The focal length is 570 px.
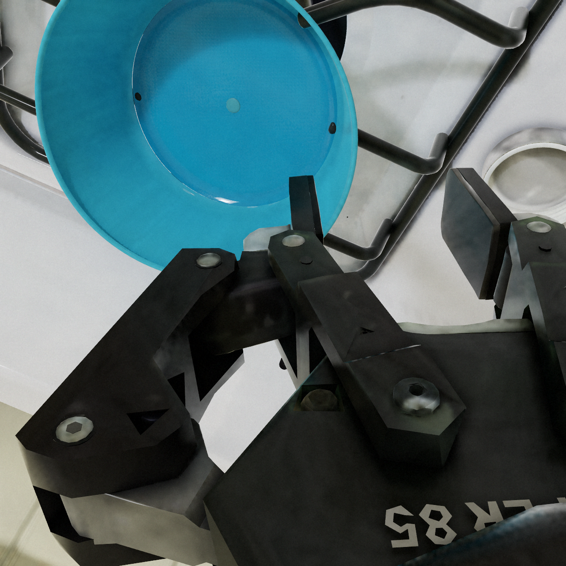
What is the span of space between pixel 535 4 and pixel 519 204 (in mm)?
88

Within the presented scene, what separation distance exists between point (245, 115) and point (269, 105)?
0.012 metres

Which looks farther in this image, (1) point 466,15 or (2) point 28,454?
(1) point 466,15

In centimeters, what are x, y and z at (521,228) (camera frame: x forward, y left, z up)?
(12.5, -5.2, 1.2)

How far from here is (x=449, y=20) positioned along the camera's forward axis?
19.4cm

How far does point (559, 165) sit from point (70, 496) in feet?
0.783

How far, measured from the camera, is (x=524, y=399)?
0.085 m

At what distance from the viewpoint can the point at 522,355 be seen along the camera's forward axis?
0.093 meters

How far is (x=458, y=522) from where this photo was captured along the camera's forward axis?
6.9 centimetres

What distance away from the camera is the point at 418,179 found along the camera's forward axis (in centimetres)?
28.4

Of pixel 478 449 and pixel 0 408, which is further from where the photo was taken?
pixel 0 408

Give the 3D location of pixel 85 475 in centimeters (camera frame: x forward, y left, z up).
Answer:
(7.8, 2.7, -2.6)

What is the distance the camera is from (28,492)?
321mm

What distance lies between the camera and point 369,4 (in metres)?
0.197

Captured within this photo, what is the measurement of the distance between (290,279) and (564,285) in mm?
49

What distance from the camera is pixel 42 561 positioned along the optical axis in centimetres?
30.1
